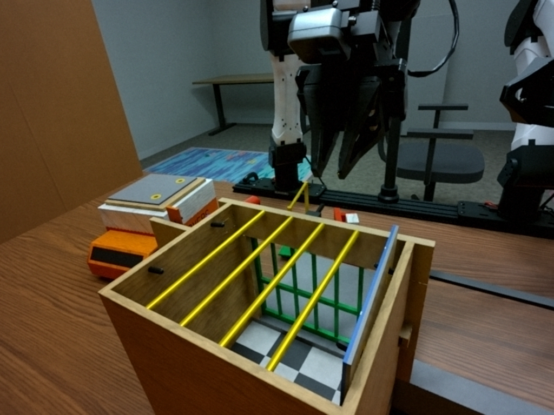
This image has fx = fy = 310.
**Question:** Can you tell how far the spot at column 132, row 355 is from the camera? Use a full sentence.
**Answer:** The spot at column 132, row 355 appears at a camera distance of 9.9 inches.

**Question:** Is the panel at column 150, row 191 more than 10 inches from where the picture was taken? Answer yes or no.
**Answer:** yes

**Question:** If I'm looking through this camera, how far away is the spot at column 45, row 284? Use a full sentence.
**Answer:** From where the picture was taken, the spot at column 45, row 284 is about 23.5 inches away.

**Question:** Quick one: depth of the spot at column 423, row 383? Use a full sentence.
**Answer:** The depth of the spot at column 423, row 383 is 12.4 inches.

